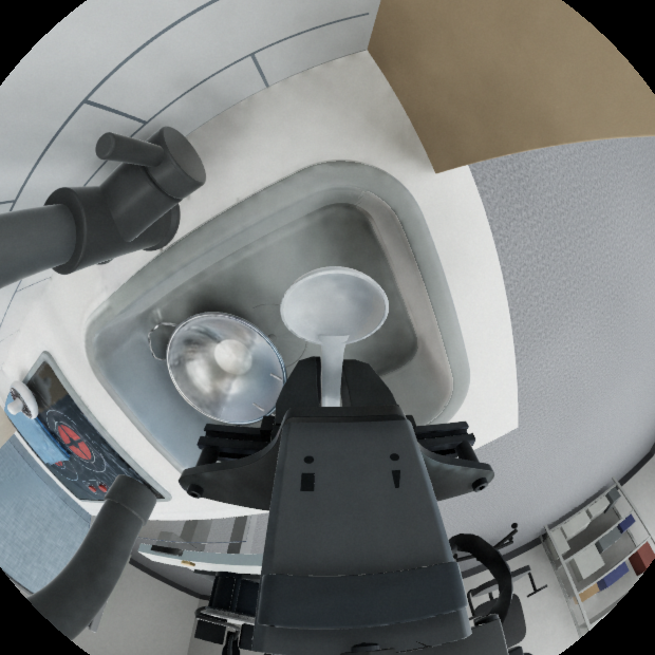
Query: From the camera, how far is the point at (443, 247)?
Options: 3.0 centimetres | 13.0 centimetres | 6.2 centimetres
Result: 13.0 centimetres
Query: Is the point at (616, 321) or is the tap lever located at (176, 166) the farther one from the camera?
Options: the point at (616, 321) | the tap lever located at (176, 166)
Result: the point at (616, 321)
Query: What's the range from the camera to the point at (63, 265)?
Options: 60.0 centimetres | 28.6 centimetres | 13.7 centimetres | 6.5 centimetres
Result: 6.5 centimetres
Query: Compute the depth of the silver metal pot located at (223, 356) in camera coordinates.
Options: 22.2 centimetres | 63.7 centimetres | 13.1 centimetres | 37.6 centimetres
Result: 22.2 centimetres
